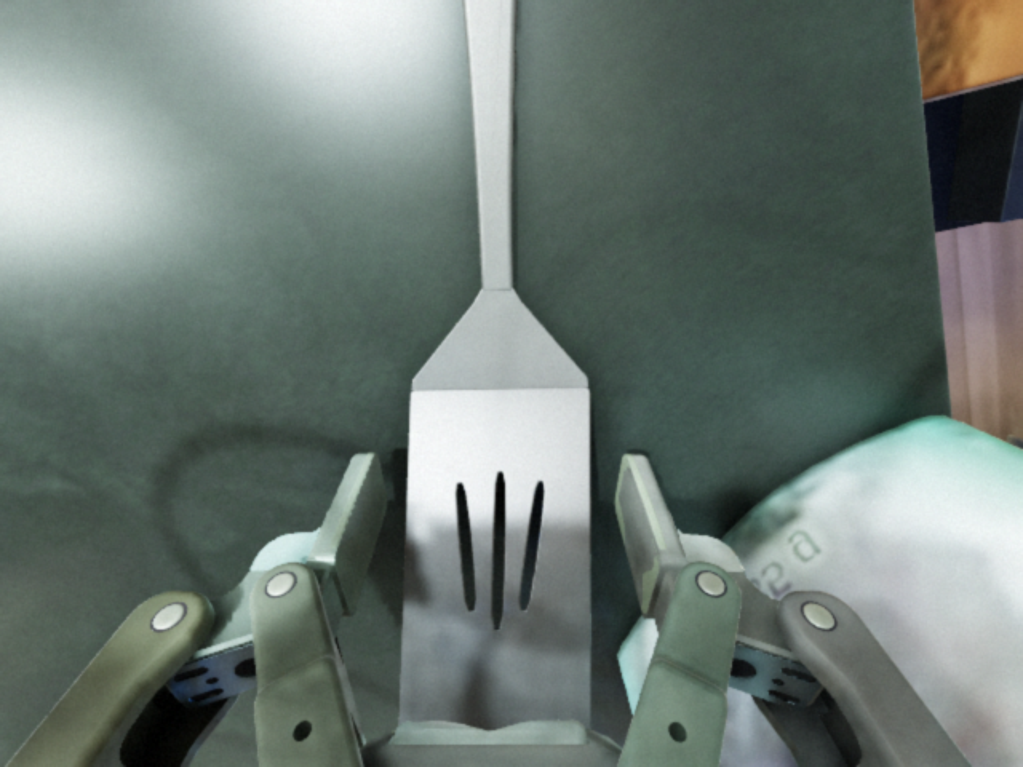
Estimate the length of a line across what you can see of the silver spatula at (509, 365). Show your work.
Real size ≈ 4.5 cm
Edges: (423, 365), (577, 365)
Apparent size = 577 − 423 = 154 px
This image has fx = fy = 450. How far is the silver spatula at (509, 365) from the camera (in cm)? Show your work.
Depth = focal length × real size / apparent size = 450 × 4.5 / 154 = 13.1 cm
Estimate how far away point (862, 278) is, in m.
0.126
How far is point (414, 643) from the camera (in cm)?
12.4
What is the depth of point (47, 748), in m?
0.065
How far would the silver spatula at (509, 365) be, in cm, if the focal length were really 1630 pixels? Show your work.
Depth = focal length × real size / apparent size = 1630 × 4.5 / 154 = 47.6 cm
